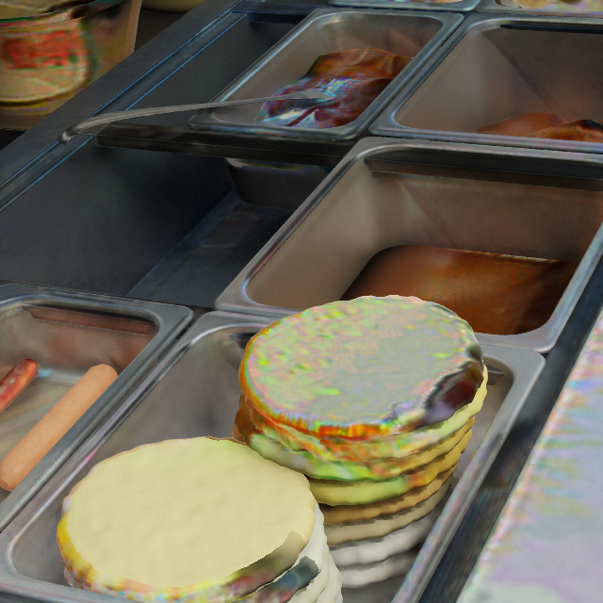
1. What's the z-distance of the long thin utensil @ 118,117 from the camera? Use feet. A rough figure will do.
5 ft
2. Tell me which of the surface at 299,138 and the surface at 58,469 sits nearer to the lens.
the surface at 58,469
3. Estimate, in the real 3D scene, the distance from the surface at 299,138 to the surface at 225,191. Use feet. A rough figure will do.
1 ft
